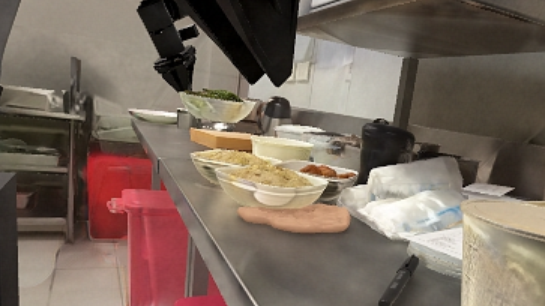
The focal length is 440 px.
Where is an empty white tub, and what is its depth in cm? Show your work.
Location: (284, 150)
Edges: (252, 146), (310, 152)
Apparent span = sqrt((310 - 252)^2 + (152 - 146)^2) = 58 px
Real span: about 12.3 cm
Depth = focal length * real span / apparent span = 440 * 12.3 / 58 = 93.3 cm
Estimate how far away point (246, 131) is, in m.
1.801
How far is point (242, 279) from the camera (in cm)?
41.0
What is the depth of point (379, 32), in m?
0.791
